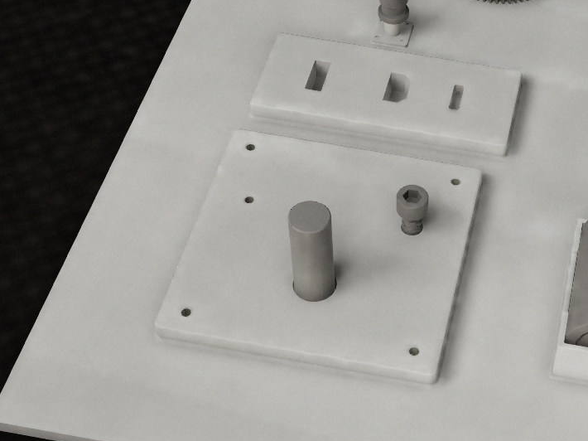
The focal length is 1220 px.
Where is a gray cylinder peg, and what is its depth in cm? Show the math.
Location: (303, 218)
Edges: (290, 252), (332, 249)
Span in the image = √((332 − 290)² + (252 − 249)²) = 42 px
Real span ≈ 1.6 cm
Distance = focal length × real span / span in the image = 1220 × 1.6 / 42 = 46.5 cm
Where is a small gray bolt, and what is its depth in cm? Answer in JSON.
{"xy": [416, 201], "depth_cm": 49.4}
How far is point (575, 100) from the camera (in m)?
0.567
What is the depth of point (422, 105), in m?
0.548
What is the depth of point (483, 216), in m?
0.521
